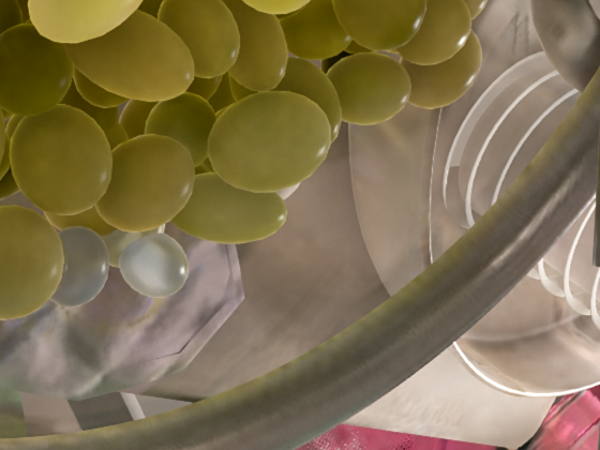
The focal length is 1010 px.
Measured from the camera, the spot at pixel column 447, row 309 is 9.3 inches away.
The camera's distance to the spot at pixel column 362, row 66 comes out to 9.0 inches.
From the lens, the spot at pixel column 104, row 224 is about 8.7 inches away.
